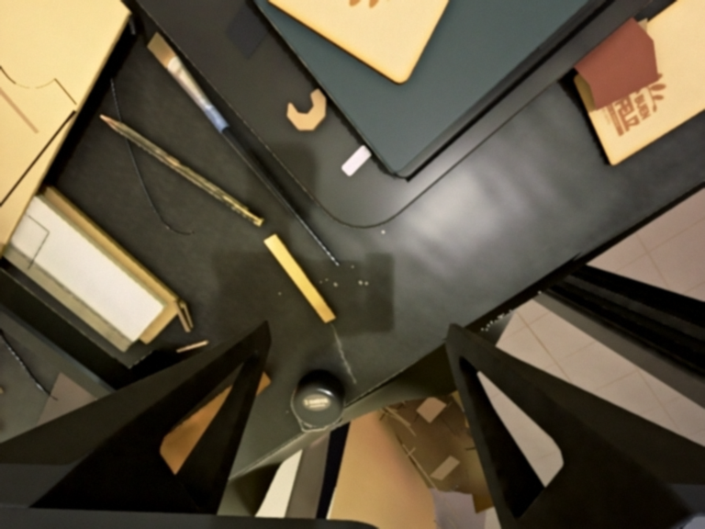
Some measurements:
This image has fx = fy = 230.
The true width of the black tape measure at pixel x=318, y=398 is 5 cm.
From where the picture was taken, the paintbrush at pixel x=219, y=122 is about 16 cm away.
